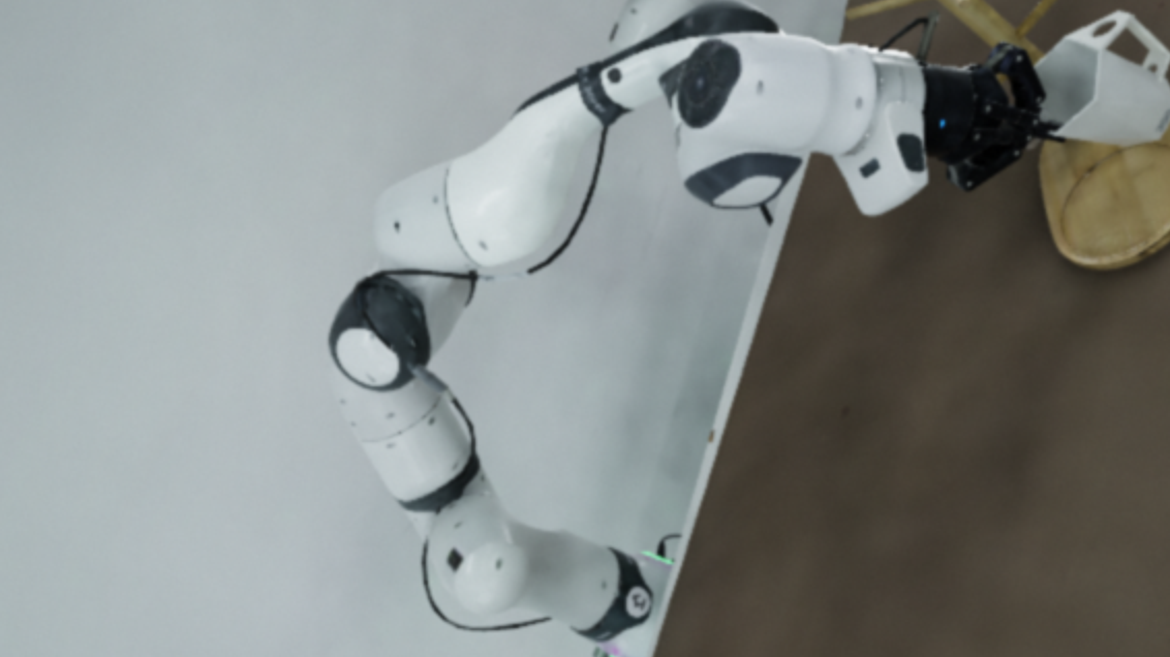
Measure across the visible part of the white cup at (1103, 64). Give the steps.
Real size ≈ 10.9 cm
Opposite edges: (1096, 21), (1116, 144)
Size in pixels = √((1116 − 1096)² + (144 − 21)²) = 125 px
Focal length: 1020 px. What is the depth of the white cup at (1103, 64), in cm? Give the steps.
Depth = focal length × real size / size in pixels = 1020 × 10.9 / 125 = 88.9 cm
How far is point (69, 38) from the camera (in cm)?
153.1
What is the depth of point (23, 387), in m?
1.456
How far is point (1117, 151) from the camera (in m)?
0.984
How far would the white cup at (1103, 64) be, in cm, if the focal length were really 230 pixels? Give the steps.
Depth = focal length × real size / size in pixels = 230 × 10.9 / 125 = 20.1 cm
